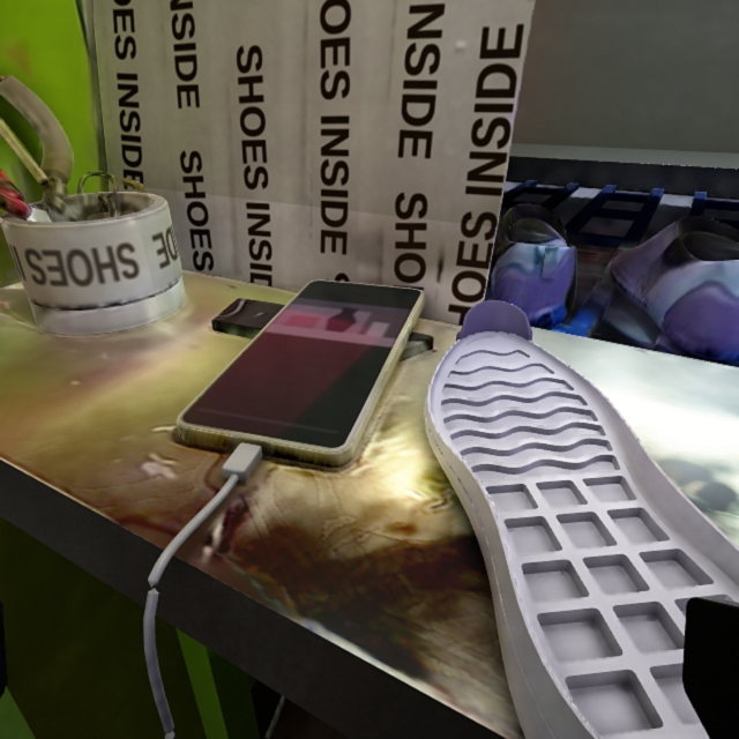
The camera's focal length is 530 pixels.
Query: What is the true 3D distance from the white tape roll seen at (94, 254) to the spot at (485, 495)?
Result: about 264 millimetres
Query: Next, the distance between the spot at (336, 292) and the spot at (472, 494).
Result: about 195 millimetres
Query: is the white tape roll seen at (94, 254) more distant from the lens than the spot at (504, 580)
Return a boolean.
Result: true
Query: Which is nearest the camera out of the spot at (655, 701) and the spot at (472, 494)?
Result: the spot at (655, 701)
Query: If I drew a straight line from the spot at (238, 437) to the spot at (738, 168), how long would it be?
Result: about 1013 millimetres
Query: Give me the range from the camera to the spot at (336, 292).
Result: about 341 millimetres
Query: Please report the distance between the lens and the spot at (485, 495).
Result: about 164 millimetres
